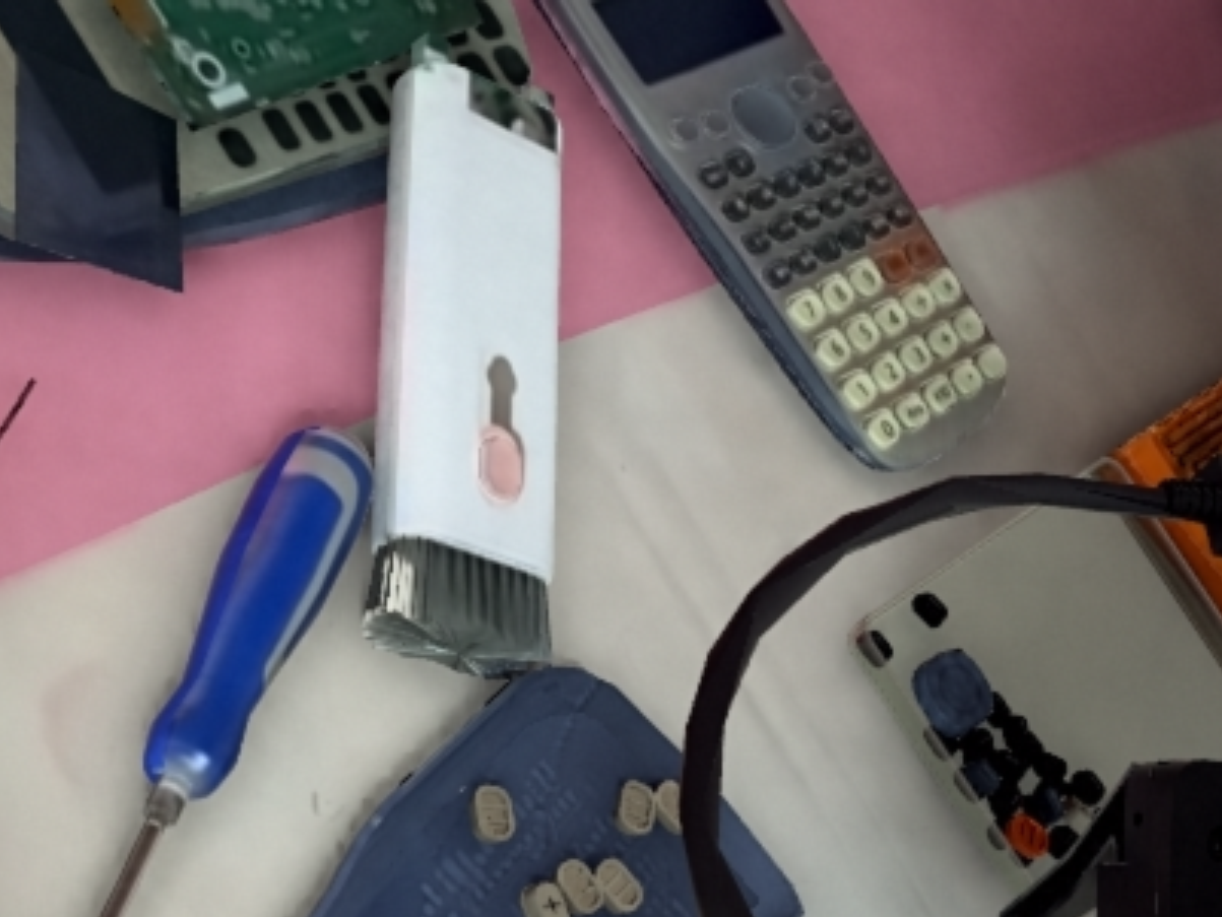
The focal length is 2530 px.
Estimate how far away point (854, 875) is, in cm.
57.2
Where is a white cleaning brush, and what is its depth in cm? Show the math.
Location: (458, 312)
Edge pixels: (378, 353), (557, 359)
Size in the image = sqrt((557 - 378)**2 + (359 - 353)**2) = 179 px
Real size ~ 3.9 cm
Depth = focal length * real size / size in the image = 2530 * 3.9 / 179 = 55.1 cm
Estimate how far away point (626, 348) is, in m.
0.592
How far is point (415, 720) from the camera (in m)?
0.512
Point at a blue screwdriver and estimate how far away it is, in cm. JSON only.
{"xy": [284, 595], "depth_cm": 48.1}
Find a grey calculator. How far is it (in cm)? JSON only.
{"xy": [793, 251], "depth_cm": 62.9}
